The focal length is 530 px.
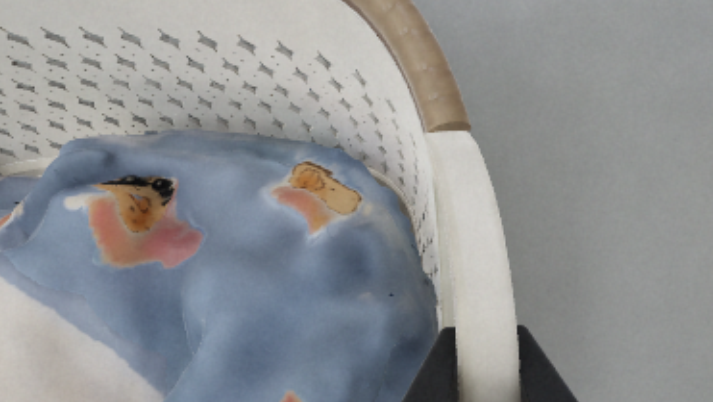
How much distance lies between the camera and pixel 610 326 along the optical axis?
27.7 centimetres

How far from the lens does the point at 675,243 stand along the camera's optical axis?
278 mm

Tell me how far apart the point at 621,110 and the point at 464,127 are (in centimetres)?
23.3

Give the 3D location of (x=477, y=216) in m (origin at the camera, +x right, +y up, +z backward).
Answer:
(0.023, -0.003, -0.096)

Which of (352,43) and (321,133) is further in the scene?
(321,133)

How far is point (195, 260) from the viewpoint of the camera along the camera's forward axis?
18.8 centimetres

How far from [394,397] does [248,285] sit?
0.054 meters

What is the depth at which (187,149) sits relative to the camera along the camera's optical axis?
22.5 cm

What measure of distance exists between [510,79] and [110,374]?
25.2 cm

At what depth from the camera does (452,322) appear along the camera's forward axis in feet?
0.405

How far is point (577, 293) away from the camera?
28.5 cm

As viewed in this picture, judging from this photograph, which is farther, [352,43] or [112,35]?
[112,35]

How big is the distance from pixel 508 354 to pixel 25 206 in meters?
0.179

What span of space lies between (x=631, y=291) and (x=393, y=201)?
0.499 ft

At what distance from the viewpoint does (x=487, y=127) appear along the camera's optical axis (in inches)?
12.40

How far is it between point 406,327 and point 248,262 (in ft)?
0.177

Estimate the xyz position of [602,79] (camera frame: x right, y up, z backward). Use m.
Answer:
(0.149, 0.073, -0.305)

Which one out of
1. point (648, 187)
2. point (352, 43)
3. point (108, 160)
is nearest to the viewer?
point (352, 43)

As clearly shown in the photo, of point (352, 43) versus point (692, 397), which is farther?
point (692, 397)

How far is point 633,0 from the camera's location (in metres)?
0.311

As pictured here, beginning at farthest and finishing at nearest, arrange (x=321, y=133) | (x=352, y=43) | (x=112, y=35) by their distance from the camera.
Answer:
(x=321, y=133) > (x=112, y=35) > (x=352, y=43)

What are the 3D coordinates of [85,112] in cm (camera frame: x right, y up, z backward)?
(-11.2, 3.7, -25.5)

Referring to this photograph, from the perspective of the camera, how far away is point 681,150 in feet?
0.941
